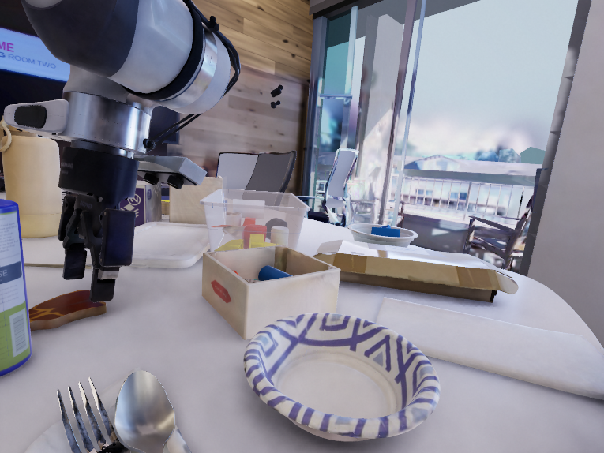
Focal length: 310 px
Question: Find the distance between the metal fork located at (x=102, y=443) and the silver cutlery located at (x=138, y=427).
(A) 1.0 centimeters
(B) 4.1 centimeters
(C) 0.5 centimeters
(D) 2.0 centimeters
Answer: (D) 2.0 centimeters

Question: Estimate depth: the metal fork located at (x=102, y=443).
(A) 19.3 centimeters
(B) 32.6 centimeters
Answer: (A) 19.3 centimeters

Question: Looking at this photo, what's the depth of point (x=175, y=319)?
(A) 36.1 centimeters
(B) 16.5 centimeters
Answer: (A) 36.1 centimeters

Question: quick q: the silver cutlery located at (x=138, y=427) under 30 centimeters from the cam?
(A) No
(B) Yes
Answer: (B) Yes

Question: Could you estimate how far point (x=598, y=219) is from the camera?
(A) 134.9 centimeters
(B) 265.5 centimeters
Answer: (A) 134.9 centimeters

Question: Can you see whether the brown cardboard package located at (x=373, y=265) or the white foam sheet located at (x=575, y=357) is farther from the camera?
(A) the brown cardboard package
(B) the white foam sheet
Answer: (A) the brown cardboard package

